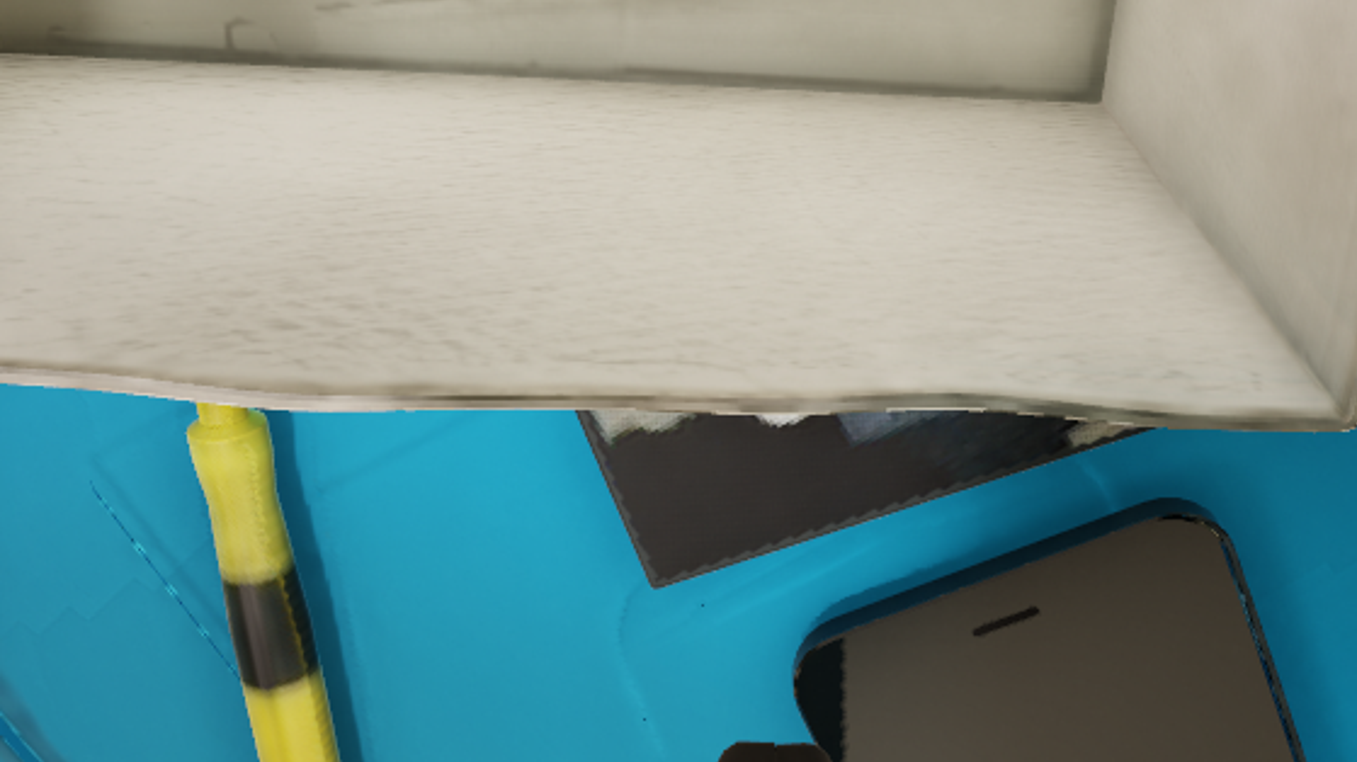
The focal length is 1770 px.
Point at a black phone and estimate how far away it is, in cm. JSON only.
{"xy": [1246, 595], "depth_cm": 25.4}
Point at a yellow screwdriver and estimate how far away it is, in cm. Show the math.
Pixel: (258, 518)
Edges: (239, 672), (317, 655)
Apparent span = √((317 − 239)² + (672 − 655)²) = 80 px
Real span ≈ 1.1 cm
Distance from the camera = focal length × real span ÷ apparent span = 1770 × 1.1 ÷ 80 = 24.3 cm
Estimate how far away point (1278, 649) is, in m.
0.267
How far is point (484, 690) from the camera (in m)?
0.263
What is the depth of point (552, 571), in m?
0.256
